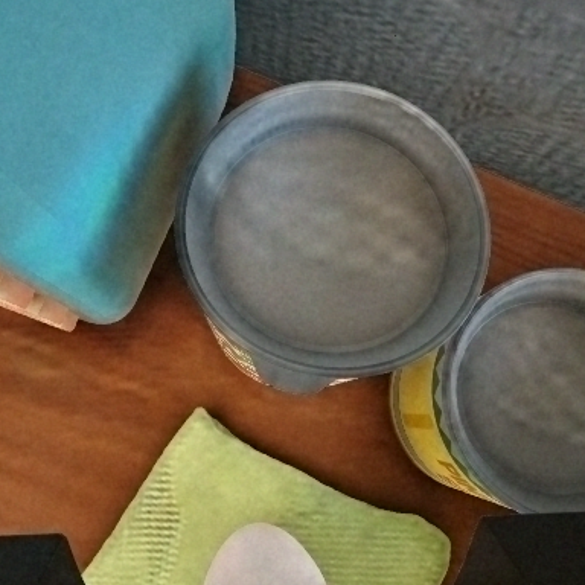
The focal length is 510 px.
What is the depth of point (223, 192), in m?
0.12
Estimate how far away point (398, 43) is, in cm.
16.9
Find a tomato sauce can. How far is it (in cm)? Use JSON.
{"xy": [329, 212], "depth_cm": 11.9}
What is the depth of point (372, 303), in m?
0.12
